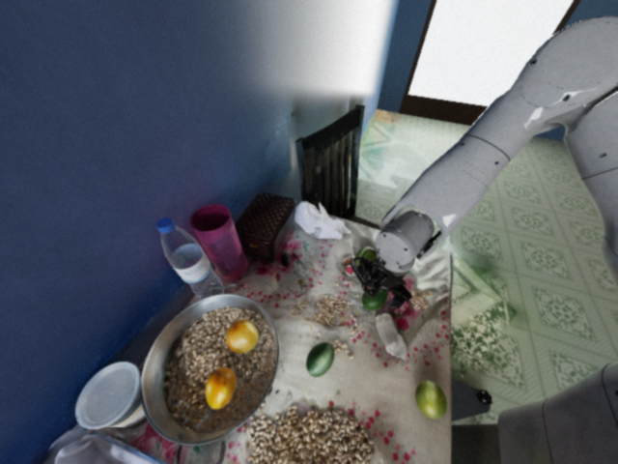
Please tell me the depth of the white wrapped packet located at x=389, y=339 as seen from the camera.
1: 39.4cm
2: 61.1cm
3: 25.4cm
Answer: 2
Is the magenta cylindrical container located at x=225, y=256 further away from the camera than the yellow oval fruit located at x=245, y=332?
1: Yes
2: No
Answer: 1
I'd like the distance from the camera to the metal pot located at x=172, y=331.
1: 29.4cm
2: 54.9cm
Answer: 2
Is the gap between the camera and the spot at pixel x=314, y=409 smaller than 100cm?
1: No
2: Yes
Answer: 2
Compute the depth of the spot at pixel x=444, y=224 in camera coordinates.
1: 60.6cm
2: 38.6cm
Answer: 2
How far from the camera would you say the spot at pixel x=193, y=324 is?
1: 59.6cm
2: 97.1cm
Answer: 1
